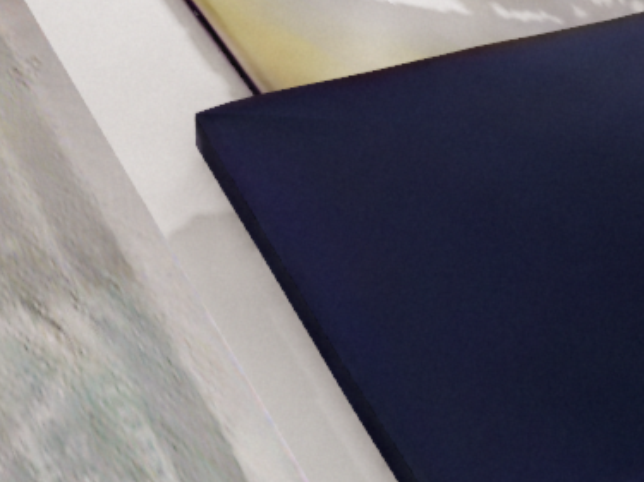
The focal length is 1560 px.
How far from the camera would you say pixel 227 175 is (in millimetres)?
392

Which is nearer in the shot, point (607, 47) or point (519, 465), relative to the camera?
point (519, 465)

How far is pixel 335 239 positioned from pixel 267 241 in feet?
0.055

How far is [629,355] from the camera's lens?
0.347 m

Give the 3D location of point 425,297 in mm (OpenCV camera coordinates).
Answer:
(24, 13, 359)

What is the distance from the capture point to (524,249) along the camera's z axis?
0.370 m

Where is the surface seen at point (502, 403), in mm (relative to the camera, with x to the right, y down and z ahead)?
(39, 35, 337)

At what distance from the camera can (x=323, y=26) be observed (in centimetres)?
44.9

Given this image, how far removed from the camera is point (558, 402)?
0.338m

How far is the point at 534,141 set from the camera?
1.303 feet

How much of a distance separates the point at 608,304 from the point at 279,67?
0.416 feet

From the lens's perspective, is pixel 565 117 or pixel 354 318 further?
pixel 565 117

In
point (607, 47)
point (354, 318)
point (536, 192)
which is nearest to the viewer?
point (354, 318)

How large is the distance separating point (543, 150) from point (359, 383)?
0.090 m

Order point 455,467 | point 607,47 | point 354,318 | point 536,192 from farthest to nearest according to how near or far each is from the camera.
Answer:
point 607,47
point 536,192
point 354,318
point 455,467

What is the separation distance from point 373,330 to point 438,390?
0.022m

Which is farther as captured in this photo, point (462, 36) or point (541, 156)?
point (462, 36)

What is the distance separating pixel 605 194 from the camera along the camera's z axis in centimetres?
38.3

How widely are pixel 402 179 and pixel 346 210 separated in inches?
0.71

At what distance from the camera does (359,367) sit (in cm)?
34.4

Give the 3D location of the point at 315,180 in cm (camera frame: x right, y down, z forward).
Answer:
(-0.2, -1.5, 38.7)

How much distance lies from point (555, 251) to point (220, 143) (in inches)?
3.52

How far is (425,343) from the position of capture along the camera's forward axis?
0.349 meters
